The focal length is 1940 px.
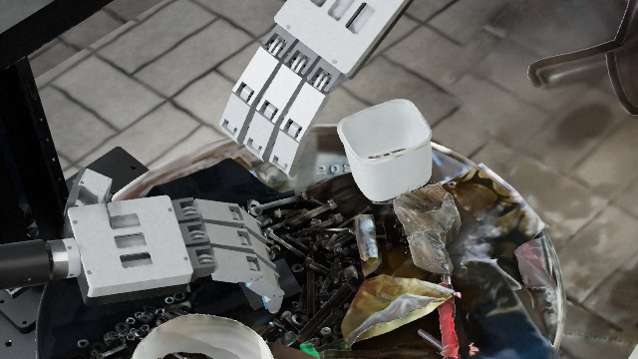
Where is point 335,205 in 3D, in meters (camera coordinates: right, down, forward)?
(0.019, 0.031, 2.259)

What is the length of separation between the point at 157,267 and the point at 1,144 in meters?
0.75

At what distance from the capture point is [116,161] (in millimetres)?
3112

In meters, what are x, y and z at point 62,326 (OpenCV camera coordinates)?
(-0.288, 0.165, 2.172)

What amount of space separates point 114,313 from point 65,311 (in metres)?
0.06

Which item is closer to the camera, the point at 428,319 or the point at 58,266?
the point at 58,266

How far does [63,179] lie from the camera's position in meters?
2.82

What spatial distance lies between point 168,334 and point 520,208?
17.59 inches

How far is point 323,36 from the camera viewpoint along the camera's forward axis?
6.688 ft

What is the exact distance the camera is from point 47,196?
2868 mm

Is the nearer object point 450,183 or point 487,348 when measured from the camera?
point 487,348

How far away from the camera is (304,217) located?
2.25 meters

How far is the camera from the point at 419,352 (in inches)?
82.45

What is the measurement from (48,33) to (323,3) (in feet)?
1.33

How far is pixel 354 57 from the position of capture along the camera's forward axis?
2.03m

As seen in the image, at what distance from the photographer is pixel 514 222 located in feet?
7.25

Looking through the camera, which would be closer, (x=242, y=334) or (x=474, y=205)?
(x=242, y=334)
